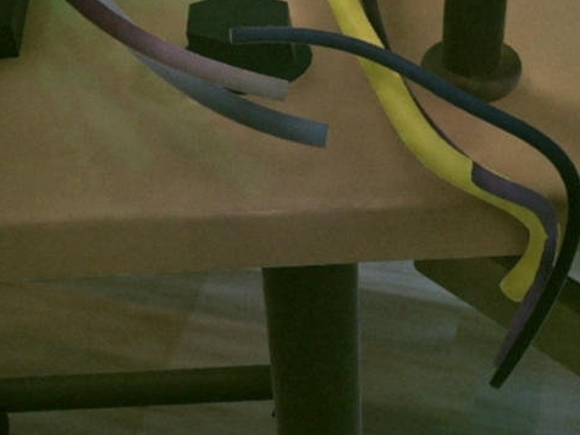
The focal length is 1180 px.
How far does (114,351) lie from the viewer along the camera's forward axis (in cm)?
122.4

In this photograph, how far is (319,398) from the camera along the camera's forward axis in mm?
409

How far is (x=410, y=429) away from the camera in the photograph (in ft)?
3.718

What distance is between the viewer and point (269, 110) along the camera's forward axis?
0.221m

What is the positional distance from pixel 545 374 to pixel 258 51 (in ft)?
3.227

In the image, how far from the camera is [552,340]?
0.266 m

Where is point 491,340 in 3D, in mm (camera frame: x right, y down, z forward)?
(205, 125, 1211)

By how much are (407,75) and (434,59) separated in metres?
0.041

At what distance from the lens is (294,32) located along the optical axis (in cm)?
21.9

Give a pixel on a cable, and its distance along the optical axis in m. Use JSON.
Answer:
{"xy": [501, 191], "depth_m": 0.206}

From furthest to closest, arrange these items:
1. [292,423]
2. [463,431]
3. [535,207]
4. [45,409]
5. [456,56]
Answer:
[463,431] > [45,409] > [292,423] > [456,56] > [535,207]

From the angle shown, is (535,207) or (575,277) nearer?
(535,207)

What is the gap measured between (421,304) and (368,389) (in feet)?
0.417

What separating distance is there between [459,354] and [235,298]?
247mm

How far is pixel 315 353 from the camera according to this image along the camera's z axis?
1.289 feet

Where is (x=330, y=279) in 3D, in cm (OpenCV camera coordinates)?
(1.3, 1.9, 37.1)

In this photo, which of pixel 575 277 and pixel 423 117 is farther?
pixel 575 277

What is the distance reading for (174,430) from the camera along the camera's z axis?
1.145 m
